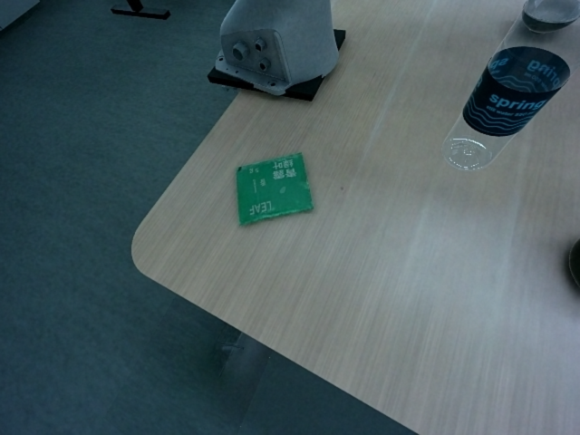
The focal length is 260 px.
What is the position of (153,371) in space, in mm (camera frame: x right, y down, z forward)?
(-494, 557, 928)

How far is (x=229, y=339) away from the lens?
93.8 cm

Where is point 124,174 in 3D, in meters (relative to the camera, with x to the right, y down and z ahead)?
(-0.884, -0.230, 1.368)

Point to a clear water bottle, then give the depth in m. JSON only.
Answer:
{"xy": [516, 66], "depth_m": 0.214}

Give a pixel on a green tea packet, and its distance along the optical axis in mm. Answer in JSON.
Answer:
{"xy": [269, 197], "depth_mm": 342}

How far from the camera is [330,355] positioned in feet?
0.85

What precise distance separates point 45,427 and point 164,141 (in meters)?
1.29

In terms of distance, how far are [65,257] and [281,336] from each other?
54.55 inches

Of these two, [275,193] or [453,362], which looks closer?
[453,362]

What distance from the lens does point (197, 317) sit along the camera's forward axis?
98.8 cm

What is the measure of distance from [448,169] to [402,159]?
0.06 m

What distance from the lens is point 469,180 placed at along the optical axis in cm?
32.0

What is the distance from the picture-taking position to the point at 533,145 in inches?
12.94

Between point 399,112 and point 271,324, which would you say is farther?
point 399,112

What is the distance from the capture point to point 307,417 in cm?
80.6

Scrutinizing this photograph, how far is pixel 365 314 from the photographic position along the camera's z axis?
0.27 m

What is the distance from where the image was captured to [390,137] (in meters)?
0.37

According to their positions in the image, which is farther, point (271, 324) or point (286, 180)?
point (286, 180)

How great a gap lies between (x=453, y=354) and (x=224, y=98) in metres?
1.62
